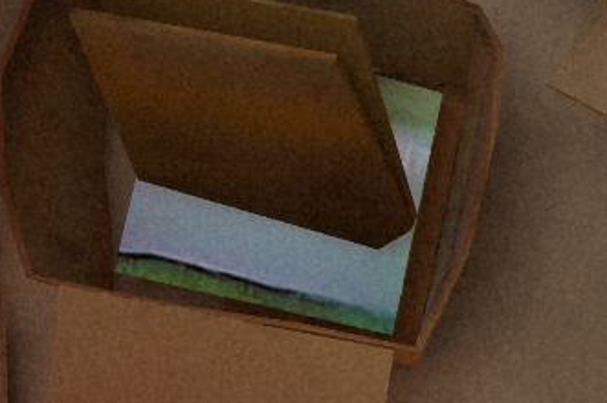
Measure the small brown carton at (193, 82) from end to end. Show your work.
Physical span ≈ 24.5 cm
Edge pixels: (84, 51), (395, 141)
Apparent span = √((395 − 84)² + (141 − 51)²) = 324 px
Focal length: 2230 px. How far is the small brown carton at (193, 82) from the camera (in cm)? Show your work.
Depth = focal length × physical span / apparent span = 2230 × 24.5 / 324 = 168.6 cm
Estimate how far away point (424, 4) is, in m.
1.677
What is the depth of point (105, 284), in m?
1.887
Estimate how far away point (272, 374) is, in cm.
163.9
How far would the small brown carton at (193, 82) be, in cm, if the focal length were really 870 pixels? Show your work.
Depth = focal length × physical span / apparent span = 870 × 24.5 / 324 = 65.8 cm
